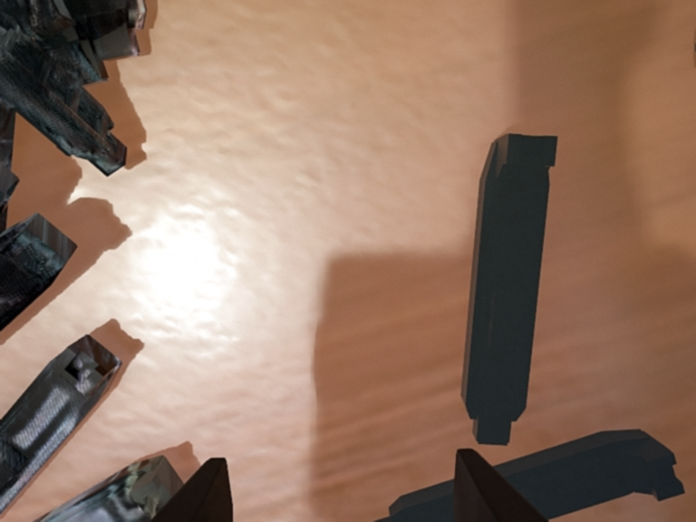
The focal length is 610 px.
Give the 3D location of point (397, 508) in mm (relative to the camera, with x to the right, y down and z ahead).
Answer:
(13, 65, 161)

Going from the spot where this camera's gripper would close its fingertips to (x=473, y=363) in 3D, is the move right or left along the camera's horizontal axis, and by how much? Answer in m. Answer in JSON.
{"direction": "right", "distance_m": 0.032}

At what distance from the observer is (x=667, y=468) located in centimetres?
15.1

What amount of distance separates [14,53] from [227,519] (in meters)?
0.104

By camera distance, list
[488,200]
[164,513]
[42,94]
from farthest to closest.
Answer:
[488,200]
[42,94]
[164,513]

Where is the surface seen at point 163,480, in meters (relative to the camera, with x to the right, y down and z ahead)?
(-0.046, 0.055, 0.153)

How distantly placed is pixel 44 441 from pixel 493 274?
0.119 meters

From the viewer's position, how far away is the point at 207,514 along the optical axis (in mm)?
92

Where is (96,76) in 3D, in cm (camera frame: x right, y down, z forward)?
(-5.8, -4.3, 14.2)

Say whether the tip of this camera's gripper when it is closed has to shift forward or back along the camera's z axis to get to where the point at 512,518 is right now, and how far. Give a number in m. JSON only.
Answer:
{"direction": "back", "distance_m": 0.029}

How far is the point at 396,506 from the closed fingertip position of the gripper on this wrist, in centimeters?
6.0

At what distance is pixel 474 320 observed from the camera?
0.151 meters

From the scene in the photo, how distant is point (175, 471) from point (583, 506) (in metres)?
0.106

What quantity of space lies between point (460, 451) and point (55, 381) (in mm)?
102

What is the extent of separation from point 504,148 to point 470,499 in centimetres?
7.7

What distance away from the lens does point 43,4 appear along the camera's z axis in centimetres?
12.2

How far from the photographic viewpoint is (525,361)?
0.150 metres

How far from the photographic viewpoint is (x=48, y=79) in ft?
0.443

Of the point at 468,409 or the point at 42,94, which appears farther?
the point at 468,409

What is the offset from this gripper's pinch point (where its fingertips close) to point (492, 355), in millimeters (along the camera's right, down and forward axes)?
(36, -16, 40)

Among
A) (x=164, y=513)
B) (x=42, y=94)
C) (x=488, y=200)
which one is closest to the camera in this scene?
(x=164, y=513)

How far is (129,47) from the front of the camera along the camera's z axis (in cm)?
14.1

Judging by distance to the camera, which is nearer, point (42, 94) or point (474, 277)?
point (42, 94)

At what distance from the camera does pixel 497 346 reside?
14.8 centimetres

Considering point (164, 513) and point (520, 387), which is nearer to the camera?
point (164, 513)

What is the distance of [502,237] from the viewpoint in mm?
145
